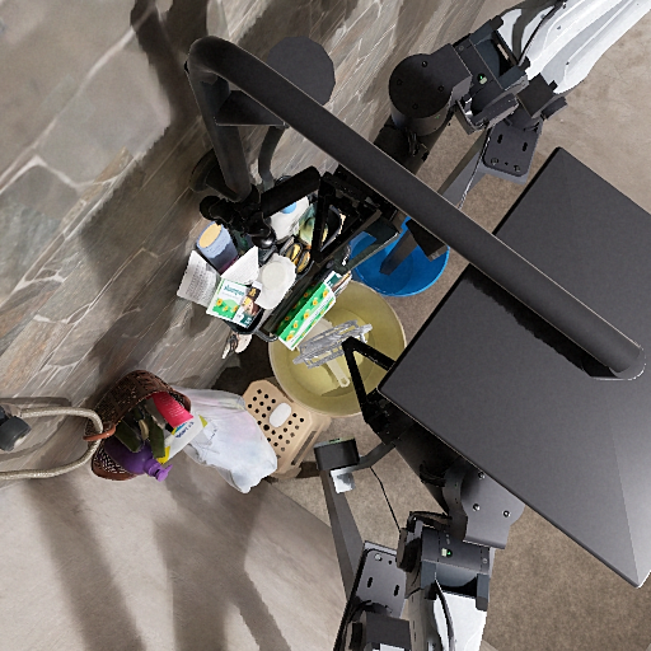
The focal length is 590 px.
Any idea how far the green shampoo sachet strip located at column 319, row 300 is from the white packet located at column 195, row 286? -> The distance of the green shampoo sachet strip located at column 319, row 300 from the white packet located at column 195, row 286 is about 275 millimeters.
Camera-to-green shampoo sachet strip located at column 319, row 300 range? -> The camera is separated from the green shampoo sachet strip located at column 319, row 300 by 1143 millimeters.
At what distance from the camera does the brown hanging basket located at column 120, row 387 appear? -> Along the camera's viewing axis, the brown hanging basket located at column 120, row 387 is 1018 millimeters out.
